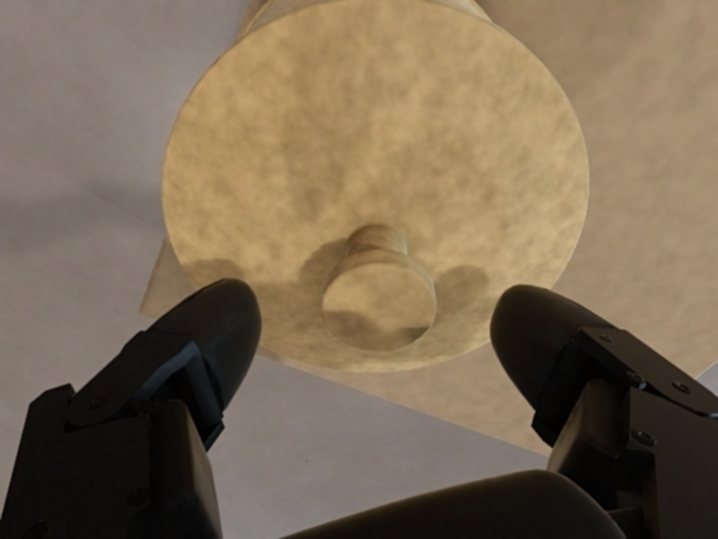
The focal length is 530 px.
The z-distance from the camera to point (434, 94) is 5.5 in.
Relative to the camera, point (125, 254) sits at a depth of 45.9 in.
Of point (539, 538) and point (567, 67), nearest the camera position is point (539, 538).
